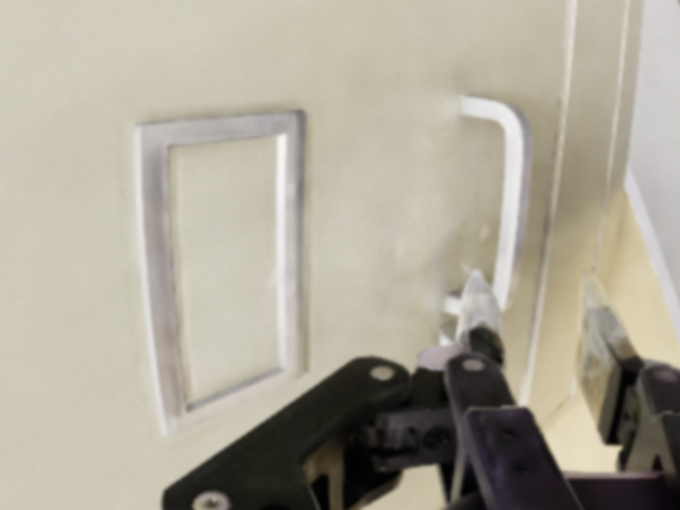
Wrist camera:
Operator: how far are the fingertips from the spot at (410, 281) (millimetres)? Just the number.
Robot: 66
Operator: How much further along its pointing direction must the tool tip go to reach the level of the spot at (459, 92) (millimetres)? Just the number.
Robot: 72
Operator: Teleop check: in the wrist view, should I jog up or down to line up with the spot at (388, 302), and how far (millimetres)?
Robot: 23 down
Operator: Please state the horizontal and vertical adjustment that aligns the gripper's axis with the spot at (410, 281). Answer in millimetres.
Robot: 36 to the left and 19 down
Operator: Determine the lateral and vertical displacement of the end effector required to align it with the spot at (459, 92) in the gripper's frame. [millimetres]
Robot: 16 to the left and 55 up
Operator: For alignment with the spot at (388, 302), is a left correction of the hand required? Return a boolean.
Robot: True
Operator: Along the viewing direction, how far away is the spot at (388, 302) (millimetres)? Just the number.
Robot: 233
